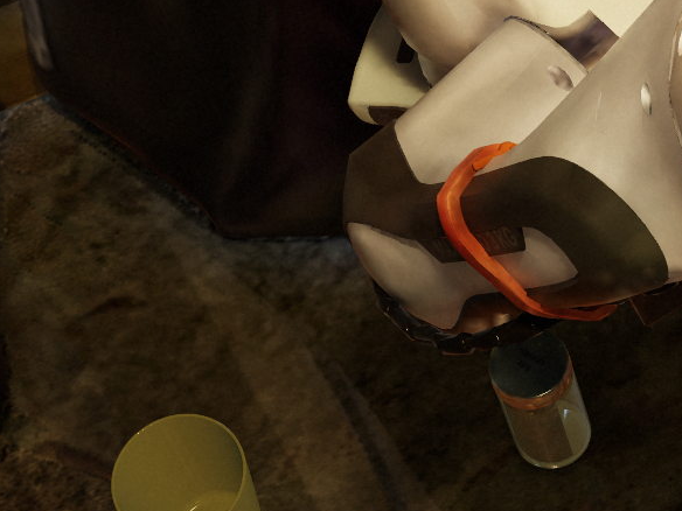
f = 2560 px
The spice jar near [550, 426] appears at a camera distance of 1.40 m.
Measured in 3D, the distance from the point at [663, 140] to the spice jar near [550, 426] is 0.59 m.
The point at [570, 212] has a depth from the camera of 0.87 m.
